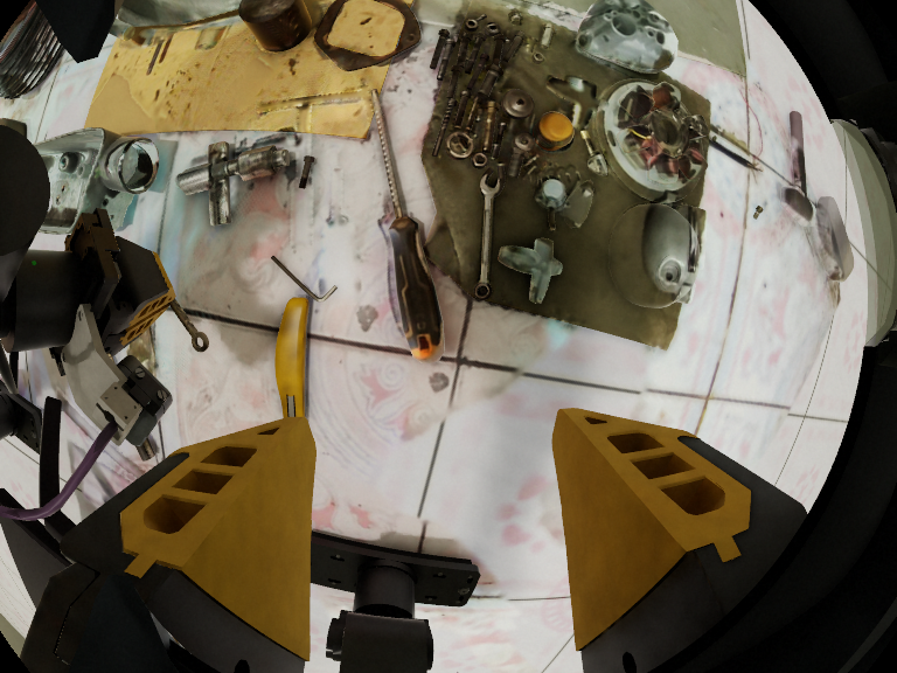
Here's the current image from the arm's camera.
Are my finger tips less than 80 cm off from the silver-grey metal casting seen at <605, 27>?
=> Yes
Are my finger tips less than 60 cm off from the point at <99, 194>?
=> Yes
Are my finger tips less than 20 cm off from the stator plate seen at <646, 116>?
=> No
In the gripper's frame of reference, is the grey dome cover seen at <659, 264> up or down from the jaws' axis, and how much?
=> Down: 1.6 cm
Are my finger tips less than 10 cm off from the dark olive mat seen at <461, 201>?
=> No
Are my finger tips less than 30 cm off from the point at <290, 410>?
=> Yes
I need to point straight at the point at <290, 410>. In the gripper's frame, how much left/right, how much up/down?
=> Left: 12.6 cm and down: 13.8 cm
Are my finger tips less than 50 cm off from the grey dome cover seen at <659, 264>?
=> Yes
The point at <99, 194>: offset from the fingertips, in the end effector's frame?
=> Left: 29.2 cm, up: 7.2 cm and forward: 18.1 cm
